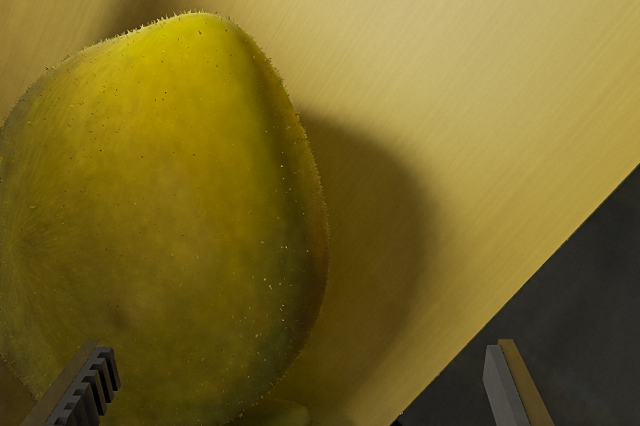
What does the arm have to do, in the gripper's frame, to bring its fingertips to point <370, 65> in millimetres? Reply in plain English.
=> The move that takes the tool tip to point <370, 65>, in its own frame, is 21mm right, 45mm up and 160mm forward.
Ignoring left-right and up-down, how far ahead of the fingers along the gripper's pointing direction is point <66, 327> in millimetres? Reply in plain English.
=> Point <66, 327> lies ahead of the gripper tips, along the gripper axis, by 58mm.
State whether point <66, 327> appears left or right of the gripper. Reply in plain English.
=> Relative to the gripper, point <66, 327> is on the left.
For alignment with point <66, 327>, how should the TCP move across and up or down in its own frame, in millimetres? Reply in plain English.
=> The in-plane displacement from the gripper axis to point <66, 327> amounts to 95mm left and 34mm down.
